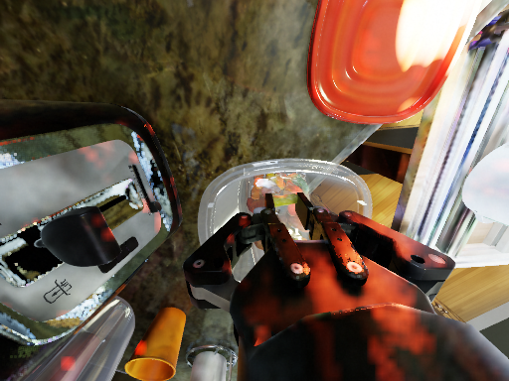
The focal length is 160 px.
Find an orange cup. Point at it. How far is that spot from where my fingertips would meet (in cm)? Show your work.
Where the fingertips would meet: pixel (283, 201), depth ~ 17.1 cm
Orange cup: pixel (148, 365), depth ~ 29.2 cm
Ahead = object depth - fingertip depth = 29.2 - 17.1 = 12.1 cm
Right of the fingertips ~ -22.3 cm
Down from the fingertips ~ 30.8 cm
Straight-line distance = sqrt(ahead**2 + right**2 + down**2) = sqrt(12.1**2 + (-22.3)**2 + 30.8**2) = 39.9 cm
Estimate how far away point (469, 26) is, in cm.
16.0
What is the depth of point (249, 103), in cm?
19.2
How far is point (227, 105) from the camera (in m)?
0.19
